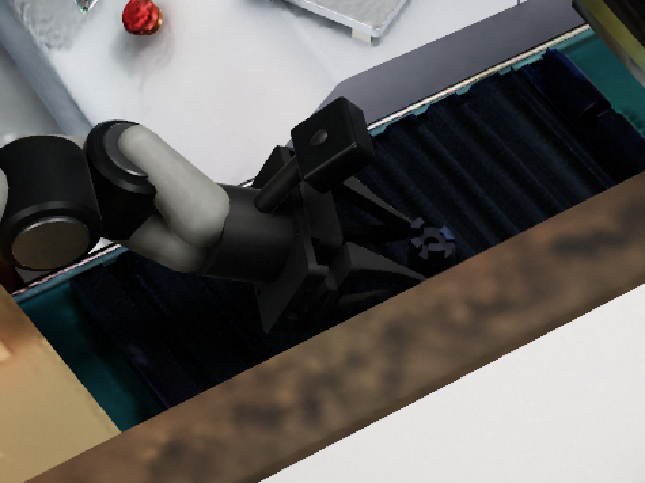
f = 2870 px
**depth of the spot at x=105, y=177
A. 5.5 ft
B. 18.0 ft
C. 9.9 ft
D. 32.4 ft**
A

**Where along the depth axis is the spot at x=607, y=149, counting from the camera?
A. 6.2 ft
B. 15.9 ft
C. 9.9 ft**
A

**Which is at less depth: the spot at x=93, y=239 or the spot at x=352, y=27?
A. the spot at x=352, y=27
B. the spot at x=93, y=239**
B

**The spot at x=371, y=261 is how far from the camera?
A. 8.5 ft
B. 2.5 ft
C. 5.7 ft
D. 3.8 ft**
C

